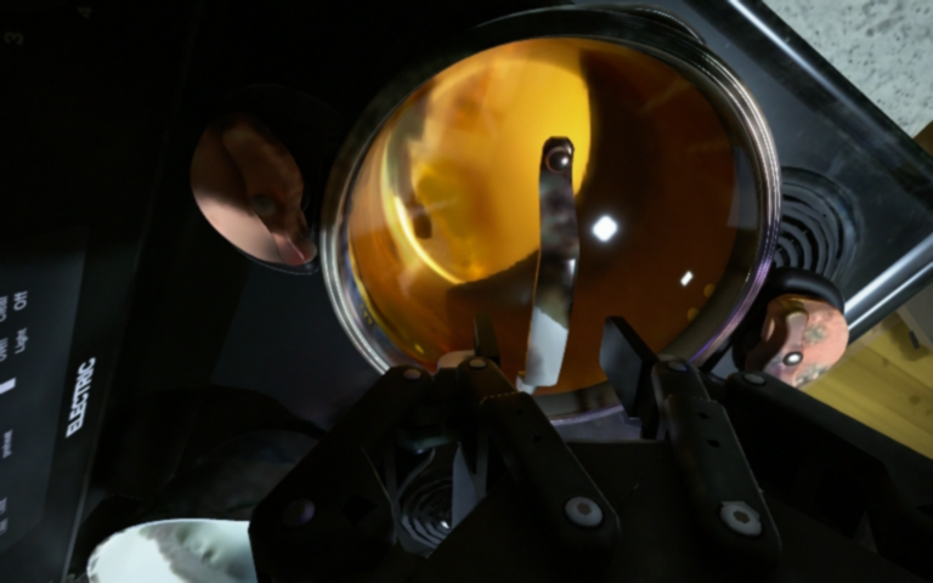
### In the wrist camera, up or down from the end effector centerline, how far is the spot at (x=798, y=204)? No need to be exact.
Moving 2 cm up aligns it.

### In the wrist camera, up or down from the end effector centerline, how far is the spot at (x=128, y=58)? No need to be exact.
Moving 10 cm up aligns it.

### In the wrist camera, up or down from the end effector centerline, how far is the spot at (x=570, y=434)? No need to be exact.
Moving 17 cm down aligns it.

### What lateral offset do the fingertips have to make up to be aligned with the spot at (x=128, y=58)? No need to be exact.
15 cm to the left to line up with the spot at (x=128, y=58).

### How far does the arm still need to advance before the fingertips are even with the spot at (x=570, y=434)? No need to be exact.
Around 15 cm forward.

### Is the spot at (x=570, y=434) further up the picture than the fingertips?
No.

